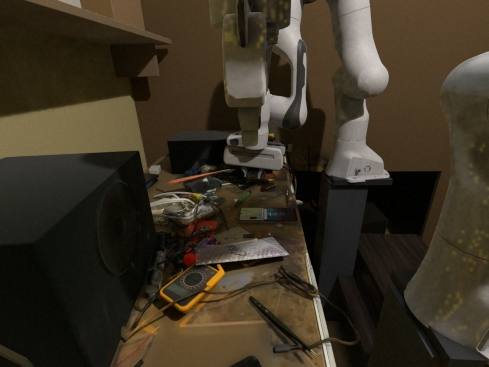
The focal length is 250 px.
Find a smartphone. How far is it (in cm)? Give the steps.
Position in the image: (276, 213)
Edge pixels: (239, 214), (296, 214)
Apparent size = 296 - 239 = 57 px
Real size ≈ 16.3 cm
Distance = focal length × real size / apparent size = 250 × 16.3 / 57 = 71.5 cm
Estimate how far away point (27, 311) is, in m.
0.271
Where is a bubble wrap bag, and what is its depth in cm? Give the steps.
Position in the image: (207, 254)
Edge pixels: (194, 255), (280, 246)
Apparent size = √((280 - 194)² + (255 - 246)²) = 86 px
Real size ≈ 19.3 cm
Distance = focal length × real size / apparent size = 250 × 19.3 / 86 = 56.1 cm
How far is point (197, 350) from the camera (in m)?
0.382
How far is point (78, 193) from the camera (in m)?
0.339
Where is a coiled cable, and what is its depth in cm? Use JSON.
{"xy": [298, 281], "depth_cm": 47.8}
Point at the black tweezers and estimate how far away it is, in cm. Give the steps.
Position in the image: (292, 334)
Edge pixels: (249, 296), (312, 352)
Apparent size = √((312 - 249)² + (352 - 296)²) = 84 px
Real size ≈ 13.6 cm
Distance = focal length × real size / apparent size = 250 × 13.6 / 84 = 40.5 cm
